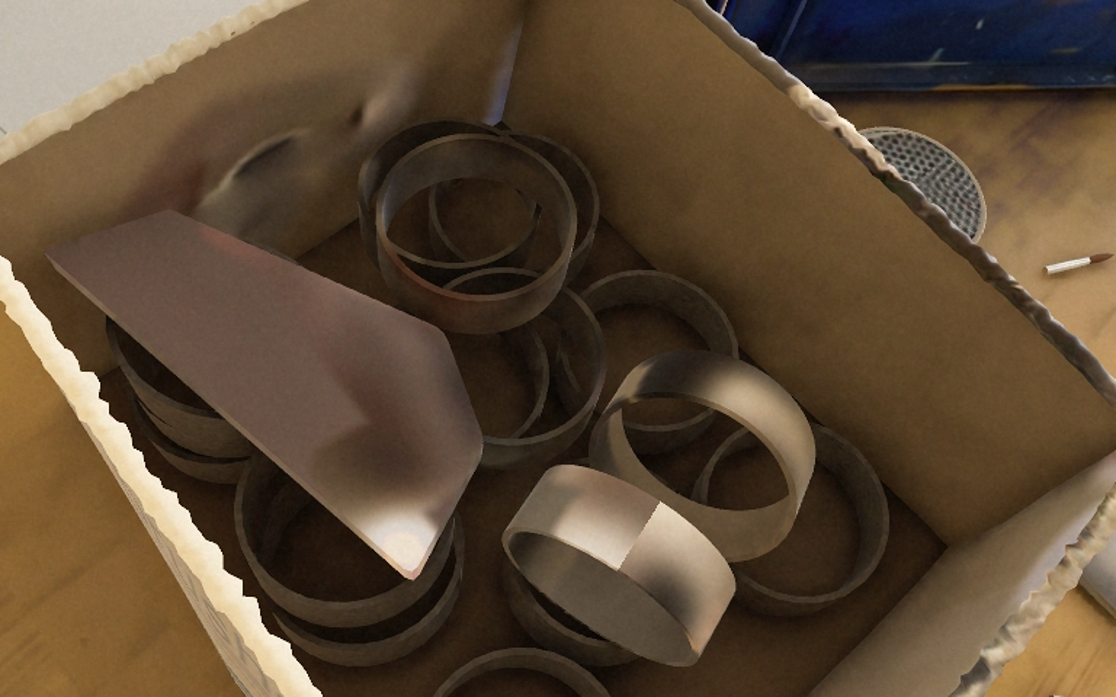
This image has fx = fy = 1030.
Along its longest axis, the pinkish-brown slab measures 16 cm.
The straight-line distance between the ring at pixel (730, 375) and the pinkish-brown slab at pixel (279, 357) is 16 cm.
